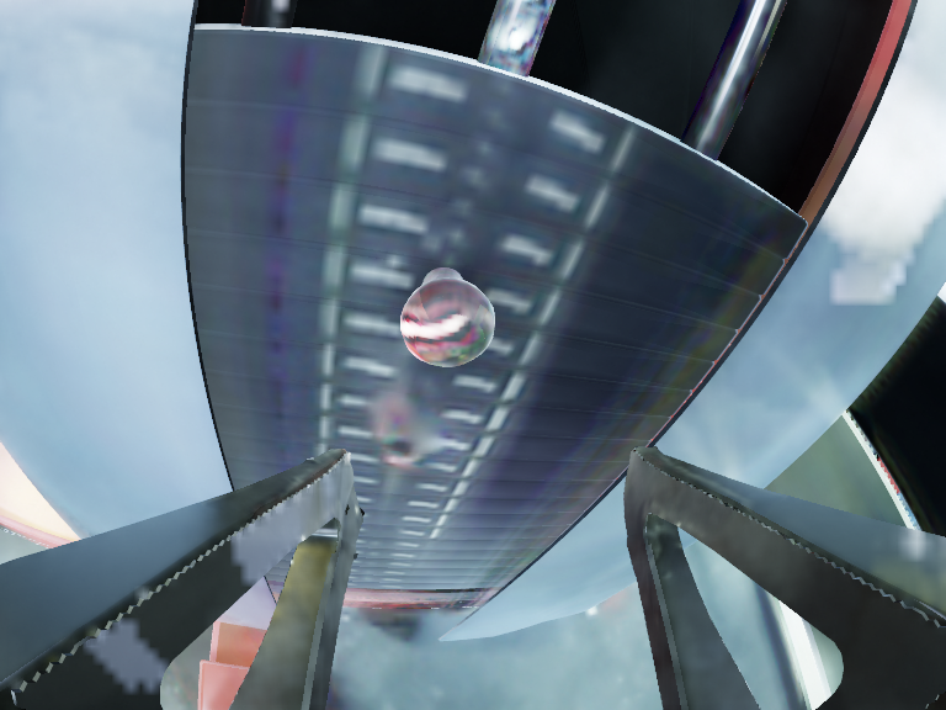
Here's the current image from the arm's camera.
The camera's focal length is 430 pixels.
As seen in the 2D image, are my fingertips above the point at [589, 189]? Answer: No.
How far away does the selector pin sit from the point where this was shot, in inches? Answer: 4.7
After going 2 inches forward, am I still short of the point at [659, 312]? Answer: Yes.
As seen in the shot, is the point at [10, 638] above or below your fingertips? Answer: Below.
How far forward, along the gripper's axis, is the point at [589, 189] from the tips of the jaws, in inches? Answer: 2.8
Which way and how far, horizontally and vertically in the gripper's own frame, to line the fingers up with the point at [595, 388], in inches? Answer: right 2.1; down 1.3
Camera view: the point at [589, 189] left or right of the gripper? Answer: right
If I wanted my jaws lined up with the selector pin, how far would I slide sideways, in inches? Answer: left 0.3
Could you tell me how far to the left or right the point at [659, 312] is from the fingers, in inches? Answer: right 2.9
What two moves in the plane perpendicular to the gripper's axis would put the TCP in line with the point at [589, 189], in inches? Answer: right 1.3; up 2.2
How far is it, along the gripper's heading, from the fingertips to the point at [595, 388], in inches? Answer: 4.3
